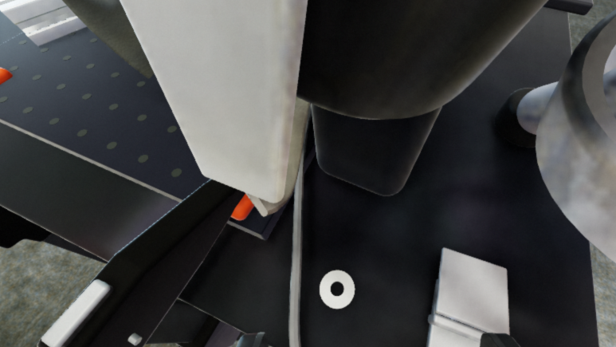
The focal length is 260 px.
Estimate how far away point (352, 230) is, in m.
0.151
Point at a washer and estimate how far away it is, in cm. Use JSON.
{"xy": [343, 277], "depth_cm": 13.6}
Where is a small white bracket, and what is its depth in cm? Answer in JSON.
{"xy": [459, 301], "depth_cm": 12.0}
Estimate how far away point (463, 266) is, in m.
0.130
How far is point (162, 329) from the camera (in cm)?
12.3
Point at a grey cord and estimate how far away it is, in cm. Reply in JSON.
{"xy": [293, 306], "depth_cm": 12.1}
